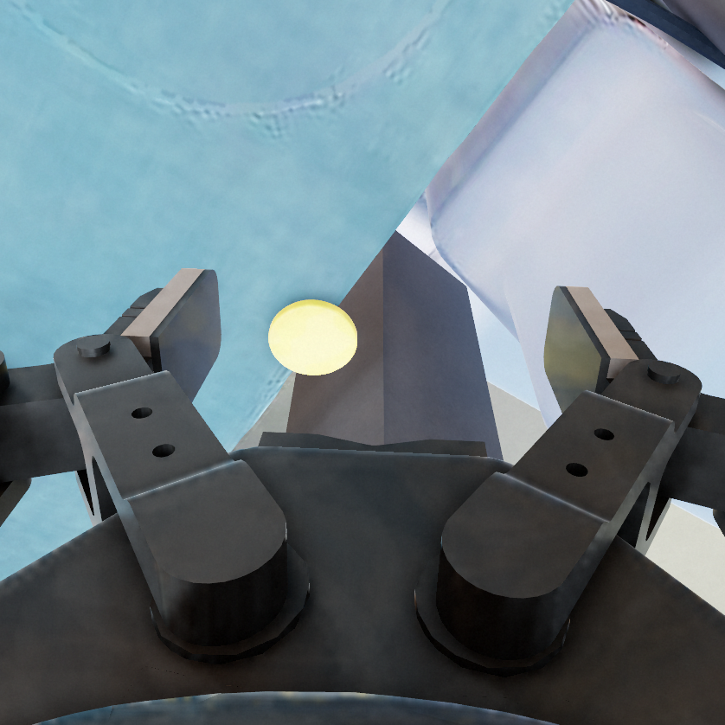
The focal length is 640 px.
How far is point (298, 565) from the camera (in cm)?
6.6
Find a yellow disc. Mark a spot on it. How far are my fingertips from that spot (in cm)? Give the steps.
Where the fingertips would meet: pixel (384, 310), depth ≈ 15.4 cm
Yellow disc: pixel (329, 337), depth ≈ 35.5 cm
Ahead = object depth − fingertip depth = 35.5 − 15.4 = 20.1 cm
Right of the fingertips ≈ -3.4 cm
Down from the fingertips ≈ 1.8 cm
Straight-line distance = √(ahead² + right² + down²) = √(20.1² + (-3.4)² + 1.8²) = 20.5 cm
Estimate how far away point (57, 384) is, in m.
0.104
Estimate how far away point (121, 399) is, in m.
0.083
